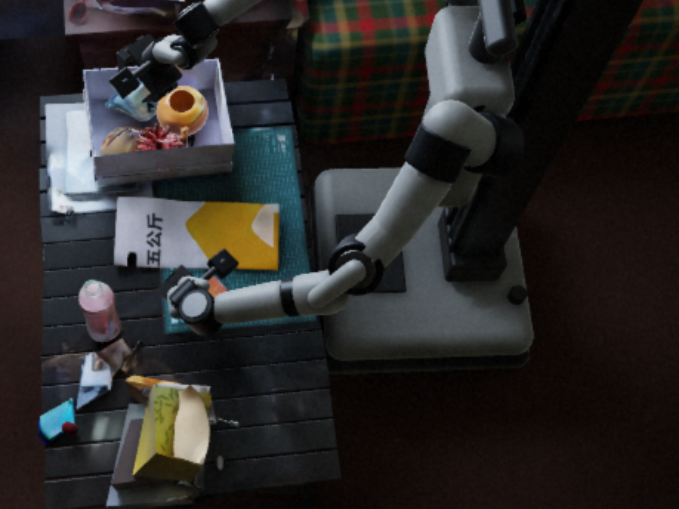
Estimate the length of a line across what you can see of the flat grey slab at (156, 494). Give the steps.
Real size: about 15.2 cm
Endpoints: (108, 497), (195, 493)
Size in pixels = sqrt((195 - 108)^2 + (497 - 493)^2) = 87 px
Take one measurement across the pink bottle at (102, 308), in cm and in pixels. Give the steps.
Real size: about 5.5 cm
Endpoints: (84, 313), (115, 306)
Size in pixels = sqrt((115 - 84)^2 + (313 - 306)^2) = 32 px
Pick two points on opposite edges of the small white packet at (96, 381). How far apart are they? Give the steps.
Real size: about 5.7 cm
Endpoints: (80, 379), (110, 383)
Size in pixels = sqrt((110 - 80)^2 + (383 - 379)^2) = 30 px
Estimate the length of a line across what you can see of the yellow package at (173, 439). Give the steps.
Real size: about 15.9 cm
Endpoints: (166, 479), (184, 389)
Size in pixels = sqrt((184 - 166)^2 + (479 - 389)^2) = 92 px
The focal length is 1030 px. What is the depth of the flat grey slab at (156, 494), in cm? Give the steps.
Depth = focal length * real size / size in pixels = 1030 * 15.2 / 87 = 180.0 cm
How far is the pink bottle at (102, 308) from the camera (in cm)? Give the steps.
Depth = focal length * real size / size in pixels = 1030 * 5.5 / 32 = 177.0 cm
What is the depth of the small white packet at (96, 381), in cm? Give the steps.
Depth = focal length * real size / size in pixels = 1030 * 5.7 / 30 = 195.7 cm
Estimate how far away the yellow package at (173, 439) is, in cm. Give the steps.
Depth = focal length * real size / size in pixels = 1030 * 15.9 / 92 = 178.0 cm
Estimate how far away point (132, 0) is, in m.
2.25
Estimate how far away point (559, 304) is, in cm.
255.2
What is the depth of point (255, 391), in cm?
193.3
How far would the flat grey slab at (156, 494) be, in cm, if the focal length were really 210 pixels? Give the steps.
Depth = focal length * real size / size in pixels = 210 * 15.2 / 87 = 36.7 cm
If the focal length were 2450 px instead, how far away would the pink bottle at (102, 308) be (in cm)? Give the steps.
Depth = focal length * real size / size in pixels = 2450 * 5.5 / 32 = 421.1 cm
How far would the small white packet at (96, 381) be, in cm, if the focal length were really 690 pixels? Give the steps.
Depth = focal length * real size / size in pixels = 690 * 5.7 / 30 = 131.1 cm
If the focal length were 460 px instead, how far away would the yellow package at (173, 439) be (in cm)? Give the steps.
Depth = focal length * real size / size in pixels = 460 * 15.9 / 92 = 79.5 cm
